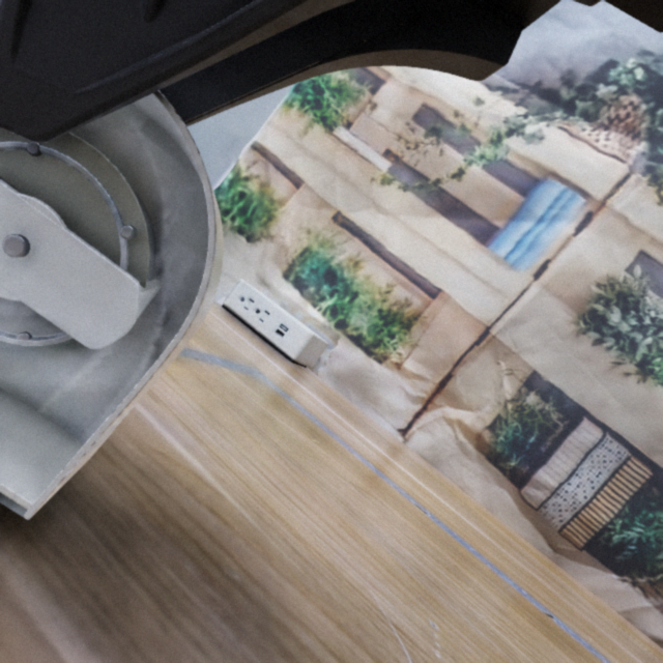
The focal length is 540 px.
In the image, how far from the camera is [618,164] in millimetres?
677

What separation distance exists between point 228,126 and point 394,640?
73.09 inches

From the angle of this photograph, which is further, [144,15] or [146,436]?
[146,436]

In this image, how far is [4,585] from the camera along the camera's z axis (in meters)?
0.110

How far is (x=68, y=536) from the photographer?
0.136m

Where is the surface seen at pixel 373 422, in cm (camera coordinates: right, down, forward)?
(5.5, 11.9, 71.1)

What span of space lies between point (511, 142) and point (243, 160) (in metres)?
0.402

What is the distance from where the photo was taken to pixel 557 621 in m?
0.390

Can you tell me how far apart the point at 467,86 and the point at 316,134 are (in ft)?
0.758

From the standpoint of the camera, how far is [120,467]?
18.2cm

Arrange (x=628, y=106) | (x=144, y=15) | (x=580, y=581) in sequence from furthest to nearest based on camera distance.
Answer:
1. (x=628, y=106)
2. (x=580, y=581)
3. (x=144, y=15)

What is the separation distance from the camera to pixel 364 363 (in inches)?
29.19

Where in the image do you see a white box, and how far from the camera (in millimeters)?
(253, 306), 740 millimeters

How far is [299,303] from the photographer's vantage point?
796 mm

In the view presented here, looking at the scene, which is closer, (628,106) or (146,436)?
(146,436)

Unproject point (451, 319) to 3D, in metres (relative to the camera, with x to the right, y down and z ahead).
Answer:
(0.155, -0.015, 0.702)

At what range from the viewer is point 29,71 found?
10.0 centimetres

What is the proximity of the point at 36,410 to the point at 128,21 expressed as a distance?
0.338 feet
